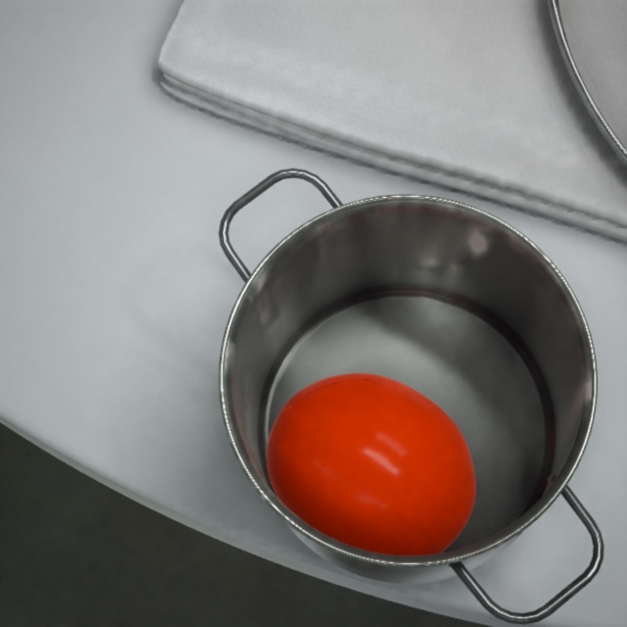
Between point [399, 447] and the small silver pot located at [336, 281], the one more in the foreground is point [399, 447].
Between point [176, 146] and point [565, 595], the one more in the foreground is point [565, 595].
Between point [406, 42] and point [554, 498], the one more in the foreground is point [554, 498].
